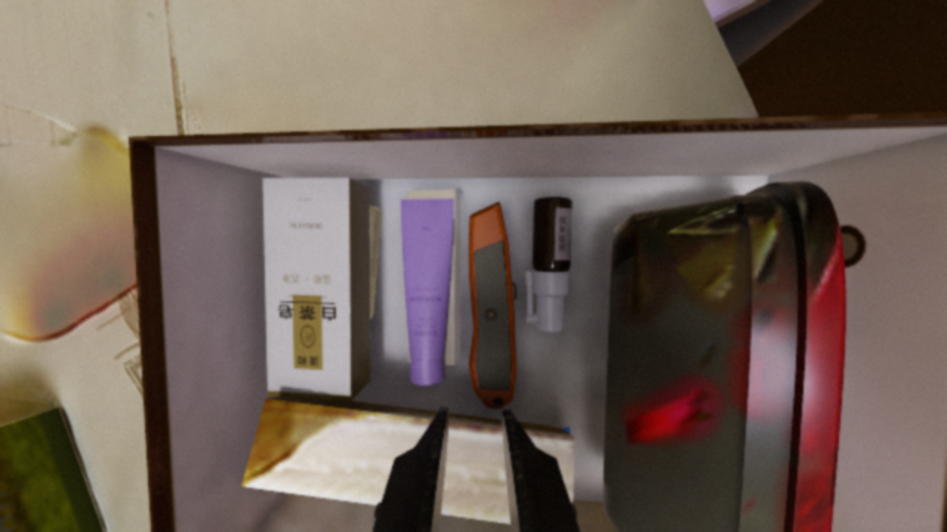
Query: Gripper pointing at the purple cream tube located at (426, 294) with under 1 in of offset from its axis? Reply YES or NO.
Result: NO.
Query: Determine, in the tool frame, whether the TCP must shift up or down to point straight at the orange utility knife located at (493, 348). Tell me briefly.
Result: It's down in the gripper's frame.
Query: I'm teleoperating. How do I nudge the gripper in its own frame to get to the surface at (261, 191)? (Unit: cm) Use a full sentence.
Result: Shift 14.2 cm to the left, 9.2 cm up and 10.6 cm forward.
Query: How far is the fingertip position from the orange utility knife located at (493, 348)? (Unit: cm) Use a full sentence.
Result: The distance from the fingertips to the orange utility knife located at (493, 348) is 9.8 cm.
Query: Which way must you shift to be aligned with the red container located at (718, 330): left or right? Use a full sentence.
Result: Measured against the claw, the red container located at (718, 330) lies right.
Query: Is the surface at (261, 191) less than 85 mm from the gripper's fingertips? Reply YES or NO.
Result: NO.
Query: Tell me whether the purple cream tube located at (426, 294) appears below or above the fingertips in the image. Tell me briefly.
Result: The purple cream tube located at (426, 294) appears above the fingertips in the image.
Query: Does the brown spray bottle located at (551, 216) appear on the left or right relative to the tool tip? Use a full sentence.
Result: Relative to my fingers, the brown spray bottle located at (551, 216) is on my right.
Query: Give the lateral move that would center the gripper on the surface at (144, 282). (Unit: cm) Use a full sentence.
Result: The off-center distance of the surface at (144, 282) from the gripper centerline is 15.3 cm to the left.
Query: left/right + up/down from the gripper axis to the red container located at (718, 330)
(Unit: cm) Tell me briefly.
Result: It's 10.4 cm to the right and 3.2 cm up.
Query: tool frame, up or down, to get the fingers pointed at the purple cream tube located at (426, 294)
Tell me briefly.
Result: Go up.
